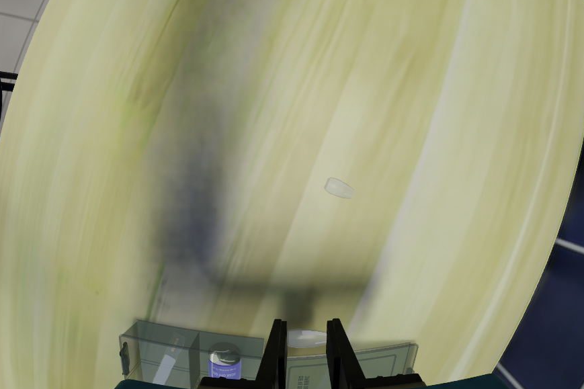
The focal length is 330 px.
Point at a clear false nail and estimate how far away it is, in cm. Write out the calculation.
Pixel: (346, 189)
Opposite edges: (326, 182), (352, 194)
Size in pixels = sqrt((352 - 326)**2 + (194 - 182)**2) = 29 px
Physical size ~ 2.4 cm
Depth = focal length * physical size / size in pixels = 330 * 2.4 / 29 = 27.3 cm
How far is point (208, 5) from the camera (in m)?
0.262
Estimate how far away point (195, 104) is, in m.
0.265
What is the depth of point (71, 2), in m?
0.260
